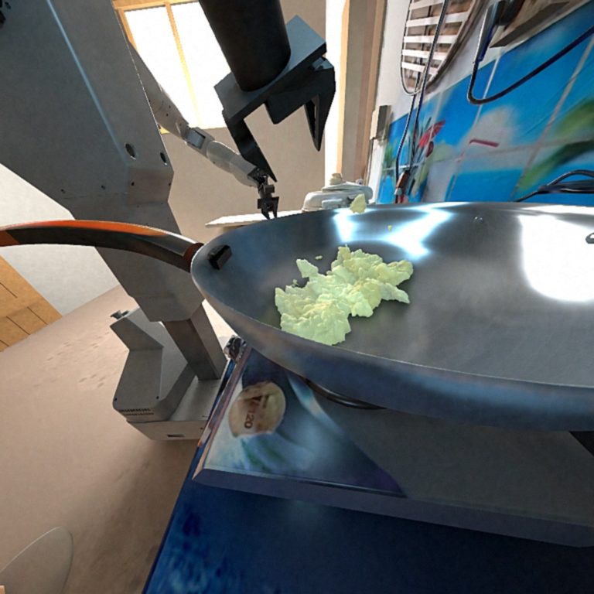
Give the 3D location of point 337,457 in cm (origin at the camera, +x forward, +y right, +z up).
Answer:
(14.9, 3.5, -13.8)

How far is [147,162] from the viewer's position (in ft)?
1.491

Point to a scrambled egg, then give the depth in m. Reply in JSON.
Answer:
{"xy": [359, 305], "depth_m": 0.223}

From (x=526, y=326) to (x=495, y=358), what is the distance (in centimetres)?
4.8

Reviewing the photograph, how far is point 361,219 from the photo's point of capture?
0.316 m

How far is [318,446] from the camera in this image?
0.157m

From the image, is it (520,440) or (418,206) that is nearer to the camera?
(520,440)

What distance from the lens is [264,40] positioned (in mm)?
137

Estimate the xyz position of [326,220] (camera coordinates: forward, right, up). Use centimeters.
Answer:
(31.9, 5.3, 14.1)

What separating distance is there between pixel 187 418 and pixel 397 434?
0.917 meters

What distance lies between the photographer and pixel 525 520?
0.406 feet

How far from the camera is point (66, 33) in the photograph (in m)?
0.307

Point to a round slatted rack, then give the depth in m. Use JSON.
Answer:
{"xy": [411, 44], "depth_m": 0.525}

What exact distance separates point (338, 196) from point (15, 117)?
0.764m

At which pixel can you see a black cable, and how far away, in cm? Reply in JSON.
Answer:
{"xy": [474, 100], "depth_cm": 29.4}

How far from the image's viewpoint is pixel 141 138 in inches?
17.43

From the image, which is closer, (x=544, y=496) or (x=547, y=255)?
(x=544, y=496)

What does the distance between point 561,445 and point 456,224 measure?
9.67 inches

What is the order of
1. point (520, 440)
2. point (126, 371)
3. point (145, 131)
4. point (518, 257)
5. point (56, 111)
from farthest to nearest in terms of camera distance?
point (126, 371) → point (145, 131) → point (56, 111) → point (518, 257) → point (520, 440)

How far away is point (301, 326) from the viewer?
15.4 cm
